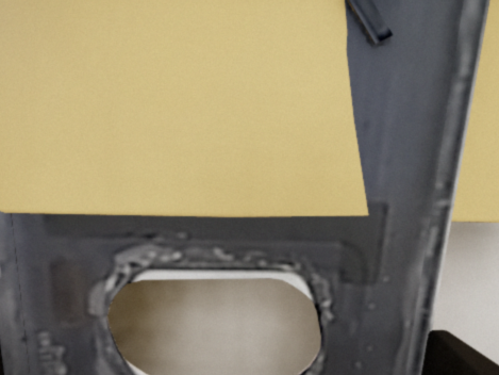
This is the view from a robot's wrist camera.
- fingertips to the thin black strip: 6.3 cm
